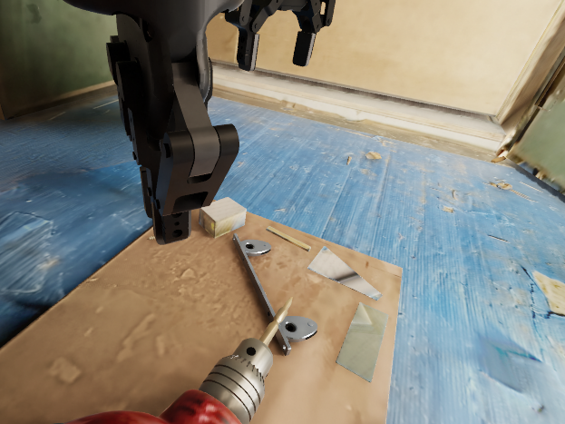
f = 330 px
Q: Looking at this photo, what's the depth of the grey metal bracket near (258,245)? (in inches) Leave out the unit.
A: 13.1
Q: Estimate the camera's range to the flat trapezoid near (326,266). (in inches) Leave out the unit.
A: 13.2
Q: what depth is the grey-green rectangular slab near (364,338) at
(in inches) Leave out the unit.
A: 10.8
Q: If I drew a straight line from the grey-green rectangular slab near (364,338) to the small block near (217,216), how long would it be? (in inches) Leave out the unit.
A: 6.7
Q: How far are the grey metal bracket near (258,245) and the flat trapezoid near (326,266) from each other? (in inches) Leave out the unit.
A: 2.6
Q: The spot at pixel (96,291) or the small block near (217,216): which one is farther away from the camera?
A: small block near (217,216)
